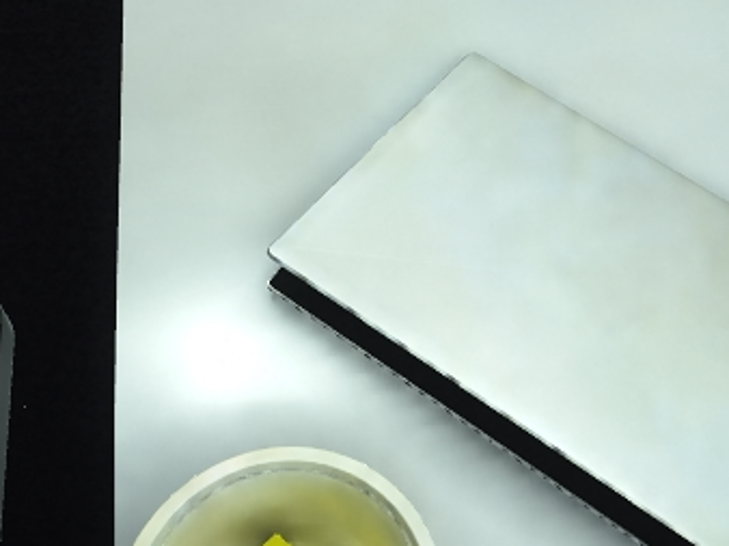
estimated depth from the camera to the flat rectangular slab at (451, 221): 0.571 meters
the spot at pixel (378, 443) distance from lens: 0.546 meters
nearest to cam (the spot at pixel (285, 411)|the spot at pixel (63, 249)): The spot at pixel (285, 411)
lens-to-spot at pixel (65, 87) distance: 1.577 meters
